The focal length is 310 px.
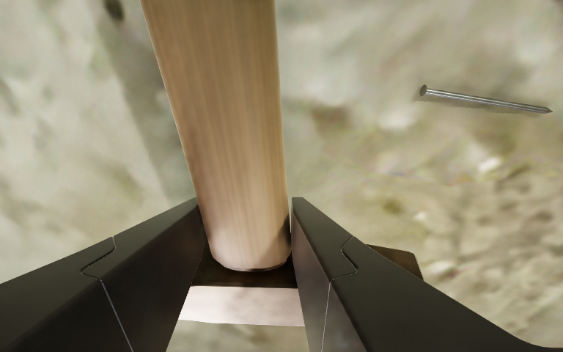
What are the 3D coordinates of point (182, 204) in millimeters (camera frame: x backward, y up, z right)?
(-93, -9, -30)

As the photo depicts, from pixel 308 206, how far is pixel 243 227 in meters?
0.02

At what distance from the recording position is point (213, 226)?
3.55 inches

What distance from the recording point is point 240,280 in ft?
0.33

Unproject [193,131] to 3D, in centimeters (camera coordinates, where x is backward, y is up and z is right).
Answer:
(-7.2, 1.0, -2.1)

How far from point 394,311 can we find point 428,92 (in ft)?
0.30

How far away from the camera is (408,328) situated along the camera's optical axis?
0.130ft

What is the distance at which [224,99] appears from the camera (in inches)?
2.60

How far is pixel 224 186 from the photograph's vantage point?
3.15 inches

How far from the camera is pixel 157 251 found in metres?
0.07

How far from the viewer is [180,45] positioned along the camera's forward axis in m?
0.06

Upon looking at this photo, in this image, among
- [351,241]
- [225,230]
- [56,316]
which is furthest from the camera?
[225,230]

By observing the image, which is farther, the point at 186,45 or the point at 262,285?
the point at 262,285

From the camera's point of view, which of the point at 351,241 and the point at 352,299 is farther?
the point at 351,241

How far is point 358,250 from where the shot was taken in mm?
62

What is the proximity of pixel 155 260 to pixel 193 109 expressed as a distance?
1.36 inches
